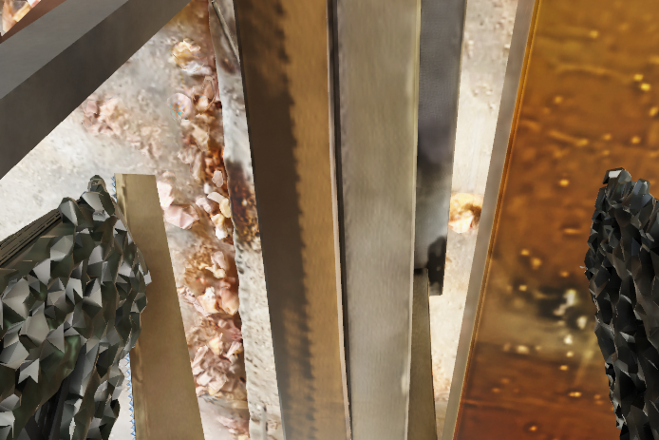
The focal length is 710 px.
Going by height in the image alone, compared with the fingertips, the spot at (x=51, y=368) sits lower.
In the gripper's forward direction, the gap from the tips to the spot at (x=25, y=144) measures 272 mm.
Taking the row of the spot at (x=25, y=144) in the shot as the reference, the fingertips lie below it.
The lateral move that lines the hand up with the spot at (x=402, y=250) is 9 mm right.
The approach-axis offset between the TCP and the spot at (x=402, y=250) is 57 mm.
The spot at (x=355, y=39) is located 59 mm from the end effector's fingertips.
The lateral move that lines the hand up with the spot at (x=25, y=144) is 199 mm left.
